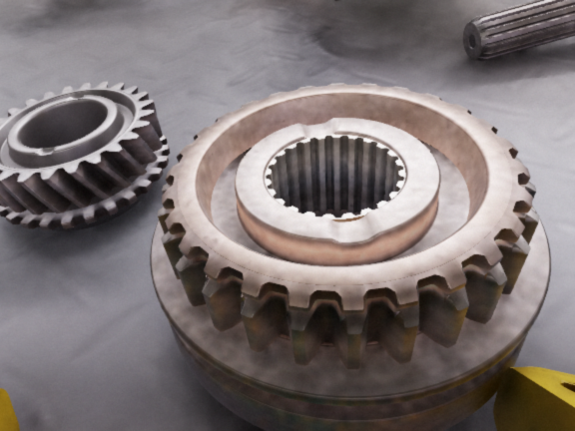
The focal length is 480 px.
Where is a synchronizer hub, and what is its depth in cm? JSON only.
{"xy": [409, 216], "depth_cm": 8.4}
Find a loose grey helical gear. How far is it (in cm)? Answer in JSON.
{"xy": [114, 136], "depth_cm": 16.8}
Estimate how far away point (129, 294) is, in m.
0.15
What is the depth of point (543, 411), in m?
0.08
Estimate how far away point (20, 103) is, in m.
0.26
